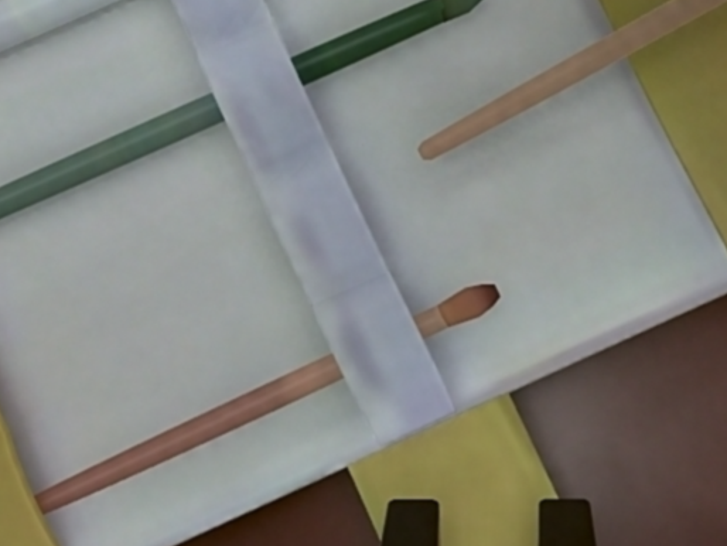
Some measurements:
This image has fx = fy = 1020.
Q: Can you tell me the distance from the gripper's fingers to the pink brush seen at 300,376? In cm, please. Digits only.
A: 4.8
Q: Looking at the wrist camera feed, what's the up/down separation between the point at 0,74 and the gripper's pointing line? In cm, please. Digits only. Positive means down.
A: -5.0
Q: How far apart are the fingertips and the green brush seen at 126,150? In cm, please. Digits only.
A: 9.7
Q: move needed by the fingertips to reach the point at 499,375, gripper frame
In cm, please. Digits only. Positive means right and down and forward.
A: [0.2, -0.7, 3.6]
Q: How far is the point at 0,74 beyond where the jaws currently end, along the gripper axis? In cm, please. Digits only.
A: 7.3
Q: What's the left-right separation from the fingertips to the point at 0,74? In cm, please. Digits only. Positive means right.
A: -9.0
